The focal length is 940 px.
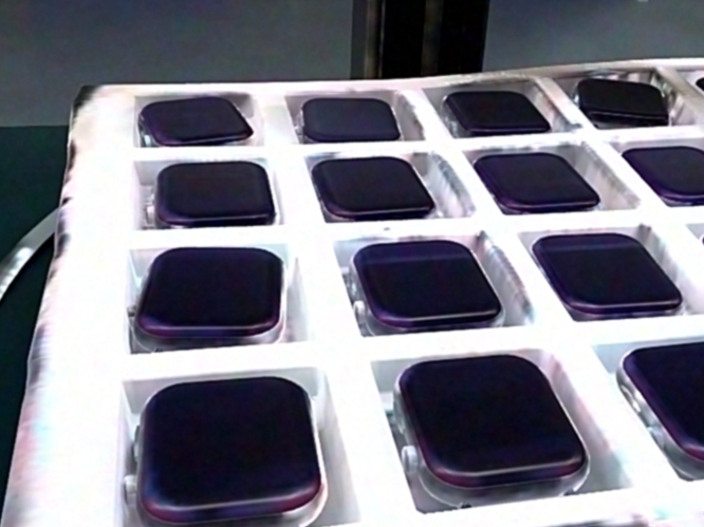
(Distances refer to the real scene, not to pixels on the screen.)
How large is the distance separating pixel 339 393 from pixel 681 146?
7.70 inches

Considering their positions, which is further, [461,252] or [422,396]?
[461,252]

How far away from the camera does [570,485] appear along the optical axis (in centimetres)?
19.4

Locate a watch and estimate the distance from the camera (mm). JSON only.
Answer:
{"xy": [482, 441], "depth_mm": 199}

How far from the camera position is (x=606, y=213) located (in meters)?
0.297

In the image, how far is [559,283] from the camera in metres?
0.260

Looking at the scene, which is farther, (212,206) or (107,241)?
(212,206)

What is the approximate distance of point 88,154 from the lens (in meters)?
0.319

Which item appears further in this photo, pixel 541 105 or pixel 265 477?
pixel 541 105

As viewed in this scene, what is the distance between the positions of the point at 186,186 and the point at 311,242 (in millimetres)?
52

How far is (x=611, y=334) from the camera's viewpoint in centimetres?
23.8

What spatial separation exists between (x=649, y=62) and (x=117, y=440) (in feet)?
0.994

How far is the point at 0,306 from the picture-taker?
0.332 metres

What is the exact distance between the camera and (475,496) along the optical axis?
0.190 meters

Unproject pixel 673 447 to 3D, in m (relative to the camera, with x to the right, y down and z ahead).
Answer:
(0.072, 0.041, 0.204)

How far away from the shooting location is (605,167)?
0.326m

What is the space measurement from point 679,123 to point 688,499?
9.06 inches

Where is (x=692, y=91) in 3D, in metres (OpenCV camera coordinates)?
(0.143, -0.072, 0.385)
